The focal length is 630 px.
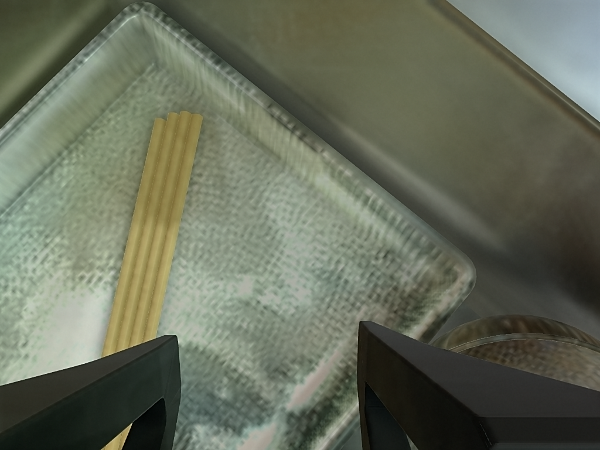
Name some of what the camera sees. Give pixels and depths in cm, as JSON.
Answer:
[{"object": "wooden chopsticks", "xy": [162, 273], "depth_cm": 31.5}]

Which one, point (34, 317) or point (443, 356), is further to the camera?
point (34, 317)

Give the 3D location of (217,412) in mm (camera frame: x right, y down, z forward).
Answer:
(-40, 91, 305)

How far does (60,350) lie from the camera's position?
316mm

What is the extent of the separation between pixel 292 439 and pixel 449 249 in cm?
11.7

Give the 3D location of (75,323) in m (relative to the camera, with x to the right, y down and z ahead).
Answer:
(-0.113, 0.050, 0.319)

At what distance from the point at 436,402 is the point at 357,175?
23.3 cm

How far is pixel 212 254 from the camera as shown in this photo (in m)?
0.324

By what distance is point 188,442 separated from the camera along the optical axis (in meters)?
0.302

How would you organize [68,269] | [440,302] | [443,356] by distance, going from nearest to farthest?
[443,356]
[440,302]
[68,269]

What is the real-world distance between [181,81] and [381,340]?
27.8 centimetres

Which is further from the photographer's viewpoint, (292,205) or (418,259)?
(292,205)

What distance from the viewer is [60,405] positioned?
0.072 metres

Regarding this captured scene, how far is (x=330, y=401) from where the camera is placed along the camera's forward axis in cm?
30.2

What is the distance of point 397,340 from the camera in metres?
0.100

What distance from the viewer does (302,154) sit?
0.311m

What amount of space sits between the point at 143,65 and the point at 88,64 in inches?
1.40

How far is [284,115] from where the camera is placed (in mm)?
305
